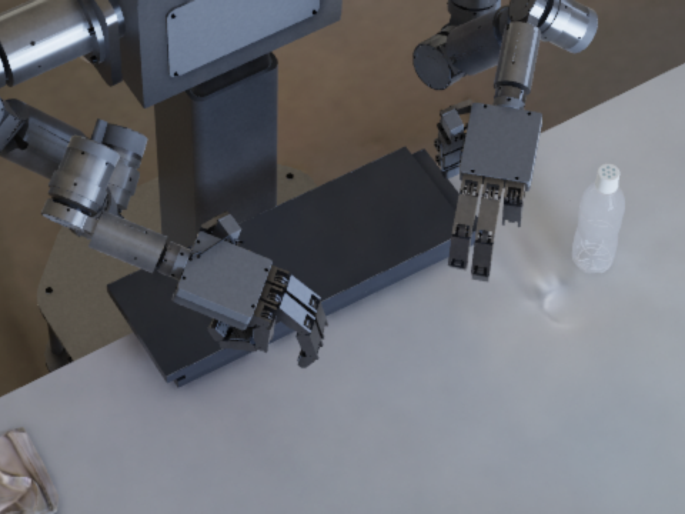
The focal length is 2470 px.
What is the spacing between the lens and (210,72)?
3371 mm

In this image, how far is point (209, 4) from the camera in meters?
3.251

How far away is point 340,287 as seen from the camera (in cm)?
348.7

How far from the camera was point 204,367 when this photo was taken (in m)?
3.438

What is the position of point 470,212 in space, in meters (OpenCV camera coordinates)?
(0.168, -0.059, 3.253)

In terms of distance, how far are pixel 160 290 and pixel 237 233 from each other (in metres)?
0.339

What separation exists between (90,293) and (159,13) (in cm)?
90.3

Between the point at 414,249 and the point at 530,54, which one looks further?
the point at 414,249

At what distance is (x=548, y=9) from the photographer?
131.48 inches

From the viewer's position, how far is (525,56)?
3.302 m

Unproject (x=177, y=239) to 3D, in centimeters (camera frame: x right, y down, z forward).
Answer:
(-25.4, -2.7, 380.9)

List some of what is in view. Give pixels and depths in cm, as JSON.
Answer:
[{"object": "clear water bottle", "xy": [592, 242], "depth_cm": 350.3}, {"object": "small folded beige cloth", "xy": [23, 487], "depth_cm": 333.9}]

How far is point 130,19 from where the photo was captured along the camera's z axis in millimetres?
3227

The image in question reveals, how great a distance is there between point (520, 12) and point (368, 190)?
39.2 cm

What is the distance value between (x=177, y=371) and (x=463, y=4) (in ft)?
2.174

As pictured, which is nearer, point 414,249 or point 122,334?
point 414,249

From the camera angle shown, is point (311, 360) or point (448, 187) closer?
point (311, 360)

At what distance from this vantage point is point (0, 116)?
317.7cm
